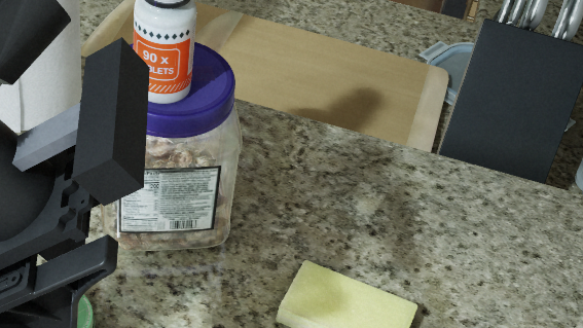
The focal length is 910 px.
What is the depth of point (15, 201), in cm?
49.4
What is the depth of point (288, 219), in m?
0.946
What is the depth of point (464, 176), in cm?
101.4
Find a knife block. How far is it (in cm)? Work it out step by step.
Position in the image: (524, 125)
Edges: (460, 82), (569, 119)
Apparent size = √((569 - 460)² + (119 - 82)²) = 115 px
True size ≈ 12.9 cm
Depth = focal length · true size / apparent size = 910 · 12.9 / 115 = 102.1 cm
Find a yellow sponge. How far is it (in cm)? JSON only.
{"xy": [375, 318], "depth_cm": 84.3}
